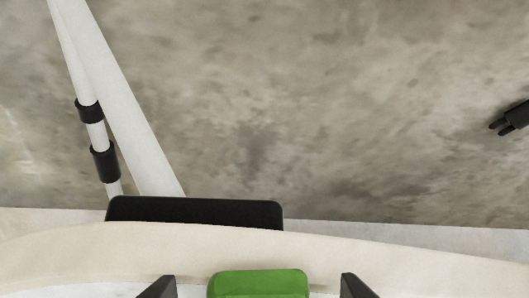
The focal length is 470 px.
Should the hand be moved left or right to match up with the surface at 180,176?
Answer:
left
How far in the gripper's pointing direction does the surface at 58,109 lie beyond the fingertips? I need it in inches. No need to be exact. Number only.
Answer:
12
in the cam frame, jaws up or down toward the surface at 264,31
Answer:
up
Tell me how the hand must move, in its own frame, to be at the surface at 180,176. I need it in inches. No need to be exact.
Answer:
left 4, down 6 and forward 14
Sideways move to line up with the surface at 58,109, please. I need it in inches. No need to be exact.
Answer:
left 7
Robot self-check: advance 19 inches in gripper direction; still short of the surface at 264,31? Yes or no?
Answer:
no
